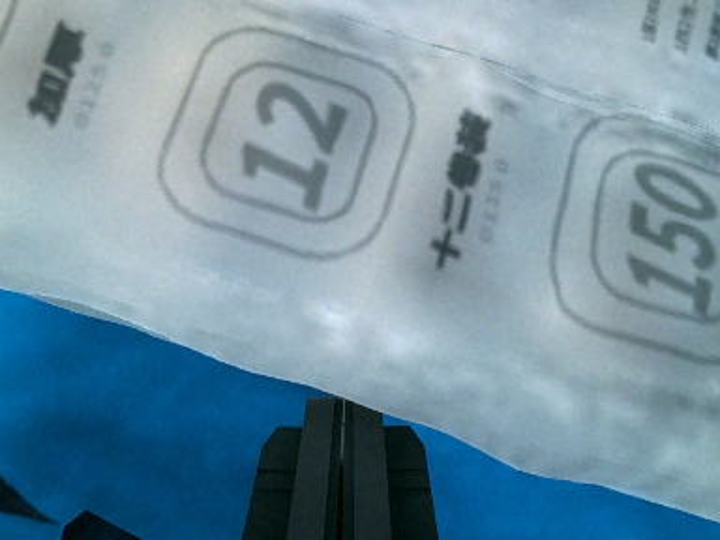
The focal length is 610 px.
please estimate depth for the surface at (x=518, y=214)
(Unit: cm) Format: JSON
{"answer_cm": 9}
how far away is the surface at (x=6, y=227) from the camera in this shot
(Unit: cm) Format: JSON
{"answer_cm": 8}
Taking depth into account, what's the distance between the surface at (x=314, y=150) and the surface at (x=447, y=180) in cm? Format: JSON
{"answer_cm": 2}
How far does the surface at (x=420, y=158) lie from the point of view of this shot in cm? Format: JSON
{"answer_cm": 9}
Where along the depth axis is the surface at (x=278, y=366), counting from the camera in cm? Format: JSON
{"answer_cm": 9}
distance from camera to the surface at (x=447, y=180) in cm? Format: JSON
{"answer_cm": 9}
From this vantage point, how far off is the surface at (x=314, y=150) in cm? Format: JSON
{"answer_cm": 9}
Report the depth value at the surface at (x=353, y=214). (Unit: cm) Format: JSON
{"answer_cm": 9}
